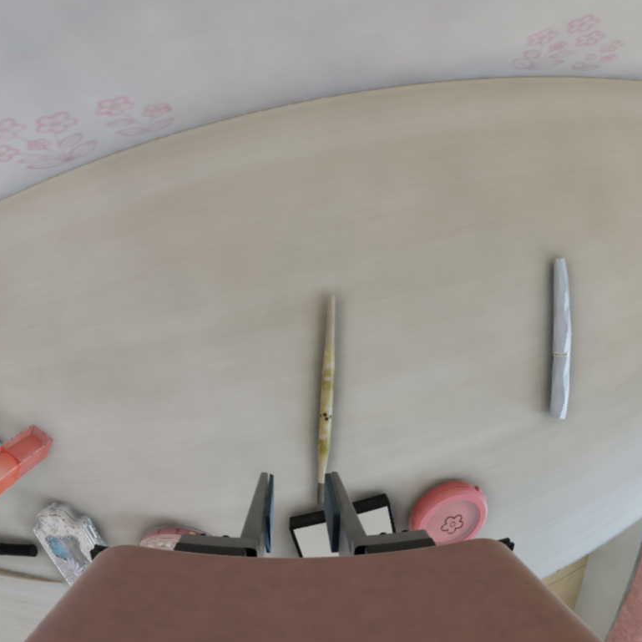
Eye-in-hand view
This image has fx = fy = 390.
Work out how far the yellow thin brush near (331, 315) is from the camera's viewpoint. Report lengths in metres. 0.232
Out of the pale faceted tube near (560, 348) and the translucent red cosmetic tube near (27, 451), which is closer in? translucent red cosmetic tube
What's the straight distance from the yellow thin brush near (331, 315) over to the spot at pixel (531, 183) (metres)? 0.172
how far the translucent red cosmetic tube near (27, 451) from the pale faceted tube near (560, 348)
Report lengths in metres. 0.378
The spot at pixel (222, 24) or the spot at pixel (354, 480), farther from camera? spot at pixel (354, 480)
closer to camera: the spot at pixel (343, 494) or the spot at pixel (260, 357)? spot at pixel (343, 494)
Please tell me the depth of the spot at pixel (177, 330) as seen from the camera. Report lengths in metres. 0.231
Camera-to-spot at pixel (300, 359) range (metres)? 0.241
